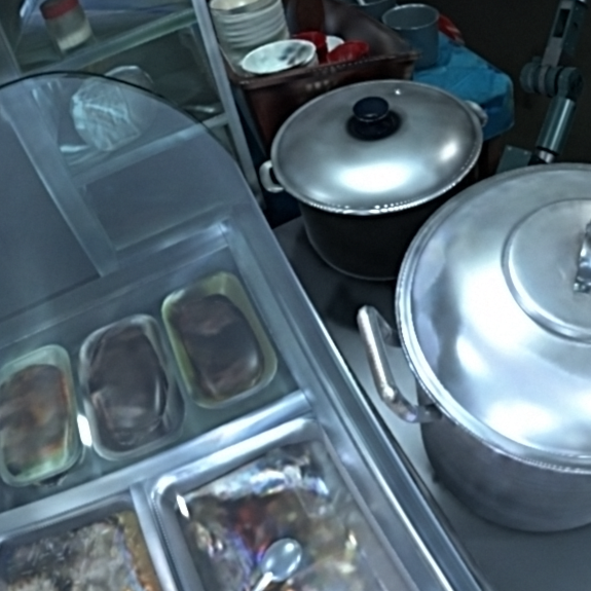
1. Is it more than 200 centimeters from the camera to the small steel lid located at (371, 167)? (Y/N)
N.
2. depth of pixel (455, 155)
The range from the camera to pixel (455, 155) is 75.8 centimeters.
3. How far from the camera would you say pixel (580, 348) is?
Looking through the camera, pixel (580, 348) is about 41.3 centimeters away.
